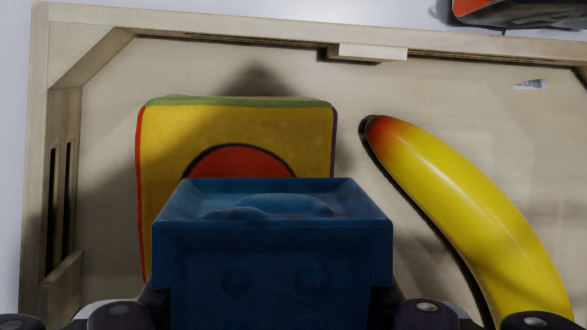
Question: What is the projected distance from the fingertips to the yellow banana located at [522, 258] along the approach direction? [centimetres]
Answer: Roughly 10.3 centimetres

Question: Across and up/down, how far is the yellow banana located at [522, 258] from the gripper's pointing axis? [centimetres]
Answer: 11.7 centimetres to the right, 3.1 centimetres down

